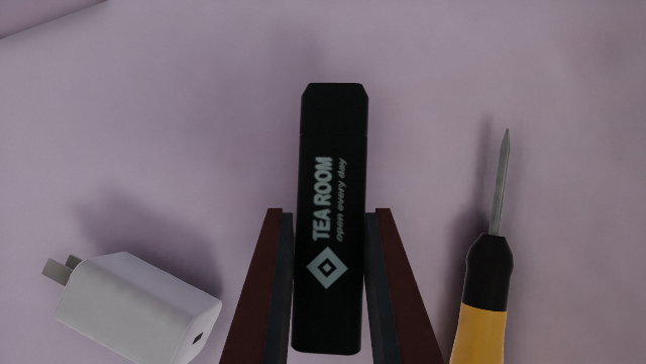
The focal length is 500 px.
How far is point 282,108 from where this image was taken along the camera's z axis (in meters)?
0.207

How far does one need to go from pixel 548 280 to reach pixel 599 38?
0.095 meters

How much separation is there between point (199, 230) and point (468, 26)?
0.138 metres

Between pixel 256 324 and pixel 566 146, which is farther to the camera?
pixel 566 146

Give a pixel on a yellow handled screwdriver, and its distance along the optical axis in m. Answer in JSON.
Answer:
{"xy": [487, 263], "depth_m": 0.174}

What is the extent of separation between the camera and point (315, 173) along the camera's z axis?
0.146 m

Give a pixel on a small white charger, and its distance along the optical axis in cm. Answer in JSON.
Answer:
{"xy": [153, 325], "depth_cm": 16.6}

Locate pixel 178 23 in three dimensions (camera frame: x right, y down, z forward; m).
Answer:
(-0.062, -0.068, 0.214)

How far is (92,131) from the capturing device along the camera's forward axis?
0.217 m

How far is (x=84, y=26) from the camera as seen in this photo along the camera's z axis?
0.220 metres

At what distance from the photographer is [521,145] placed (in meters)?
0.194

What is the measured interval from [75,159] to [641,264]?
23.4cm

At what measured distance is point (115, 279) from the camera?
17.1 centimetres

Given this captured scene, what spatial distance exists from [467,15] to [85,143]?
171 millimetres

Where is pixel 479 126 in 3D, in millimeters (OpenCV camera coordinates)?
(62, -22, 196)

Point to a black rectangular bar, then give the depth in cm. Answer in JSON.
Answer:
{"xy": [313, 309], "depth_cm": 14.4}

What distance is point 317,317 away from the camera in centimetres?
14.3

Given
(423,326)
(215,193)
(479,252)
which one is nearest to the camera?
(423,326)

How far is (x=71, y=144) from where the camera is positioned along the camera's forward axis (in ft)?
0.716
